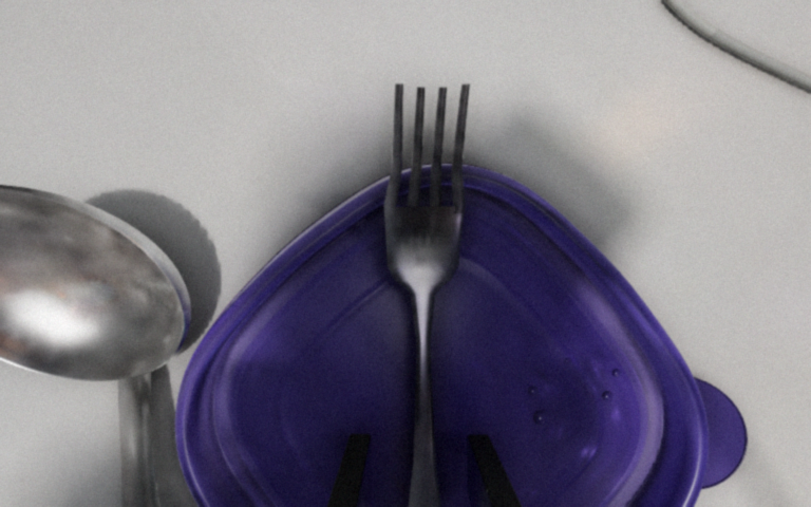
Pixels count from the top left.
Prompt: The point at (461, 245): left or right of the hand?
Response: Right, I think.

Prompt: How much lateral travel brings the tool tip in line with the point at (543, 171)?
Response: 49 millimetres right, roughly.

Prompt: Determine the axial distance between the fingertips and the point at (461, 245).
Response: Around 5 millimetres forward.

